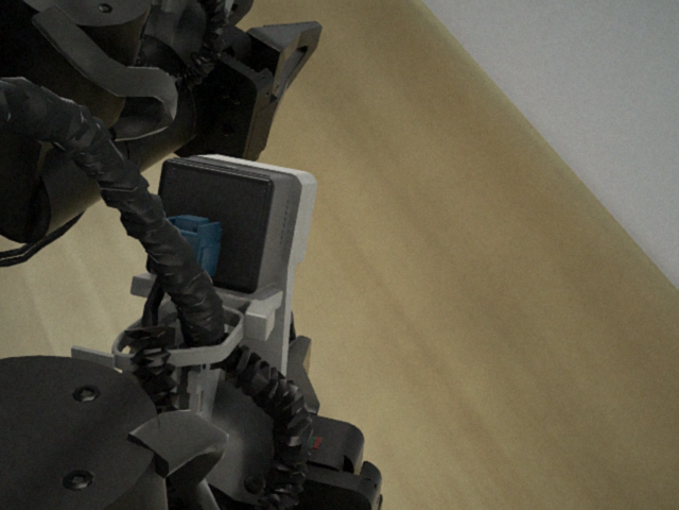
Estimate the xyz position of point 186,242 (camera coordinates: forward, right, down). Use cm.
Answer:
(25.8, -3.2, -0.3)

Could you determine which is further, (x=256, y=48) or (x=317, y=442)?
(x=256, y=48)

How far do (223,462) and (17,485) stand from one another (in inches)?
4.31

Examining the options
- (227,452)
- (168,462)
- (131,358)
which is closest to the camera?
(168,462)

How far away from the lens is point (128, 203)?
9.48 inches

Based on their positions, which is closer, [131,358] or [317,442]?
[131,358]

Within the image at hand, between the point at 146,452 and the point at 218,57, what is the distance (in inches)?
13.64

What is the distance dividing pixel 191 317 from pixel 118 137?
25.4cm

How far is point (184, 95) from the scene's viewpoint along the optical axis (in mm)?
554

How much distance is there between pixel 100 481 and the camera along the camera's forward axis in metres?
0.223

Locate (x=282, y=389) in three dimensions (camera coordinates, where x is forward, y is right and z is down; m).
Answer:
(0.297, -0.014, 0.032)

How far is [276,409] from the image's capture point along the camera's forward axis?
0.981 feet

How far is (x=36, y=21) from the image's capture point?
1.433 ft

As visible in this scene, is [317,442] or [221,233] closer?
[221,233]

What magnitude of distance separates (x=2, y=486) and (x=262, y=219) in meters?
0.099

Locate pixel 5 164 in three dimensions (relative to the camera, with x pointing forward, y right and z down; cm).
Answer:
(49.3, -13.3, -3.6)

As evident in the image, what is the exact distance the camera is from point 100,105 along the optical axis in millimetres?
477

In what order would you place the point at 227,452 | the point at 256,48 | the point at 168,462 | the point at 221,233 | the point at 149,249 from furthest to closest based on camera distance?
the point at 256,48, the point at 227,452, the point at 221,233, the point at 149,249, the point at 168,462

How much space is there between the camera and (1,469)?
227 millimetres

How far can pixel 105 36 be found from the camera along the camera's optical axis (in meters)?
0.449

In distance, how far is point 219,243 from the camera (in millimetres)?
297

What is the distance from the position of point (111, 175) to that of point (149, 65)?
0.299 meters

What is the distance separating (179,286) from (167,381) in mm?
27
